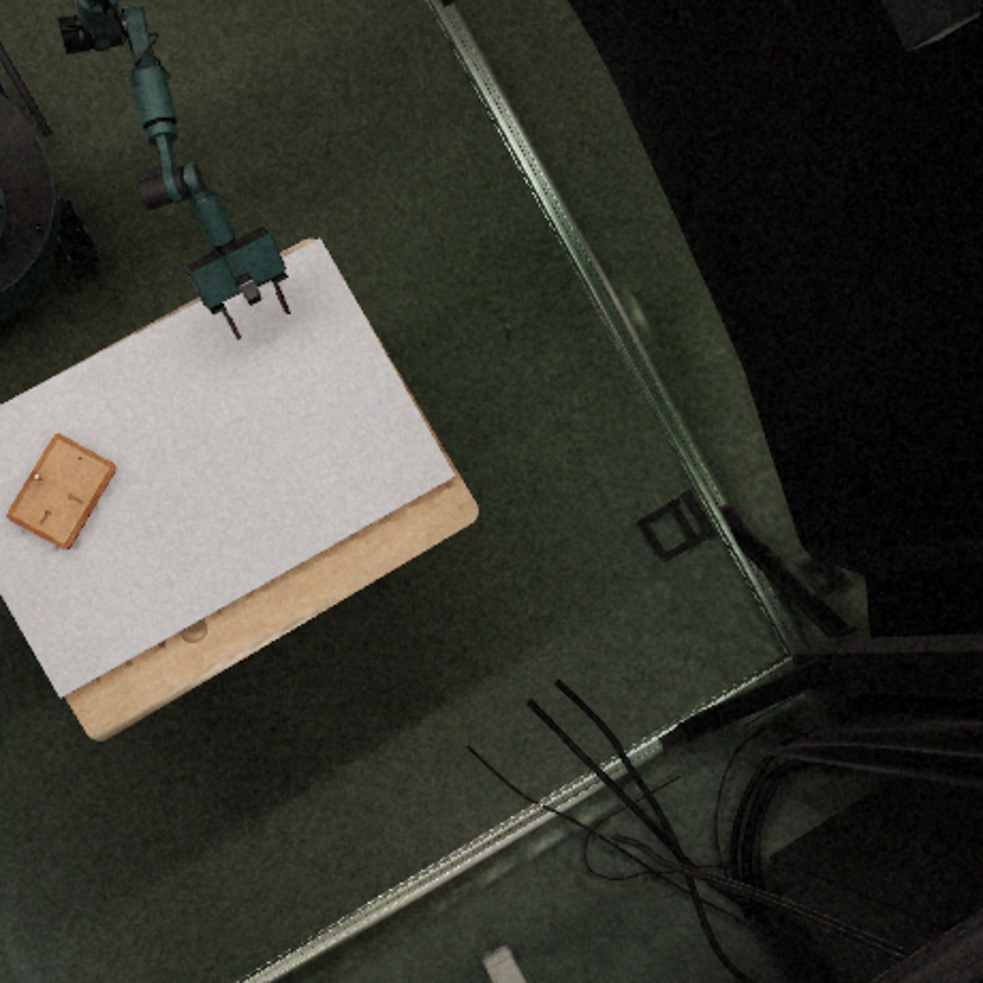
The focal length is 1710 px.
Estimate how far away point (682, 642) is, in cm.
378.1
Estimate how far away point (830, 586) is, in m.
3.844
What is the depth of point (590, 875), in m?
3.703
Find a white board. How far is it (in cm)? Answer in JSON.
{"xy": [268, 475], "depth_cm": 306.9}
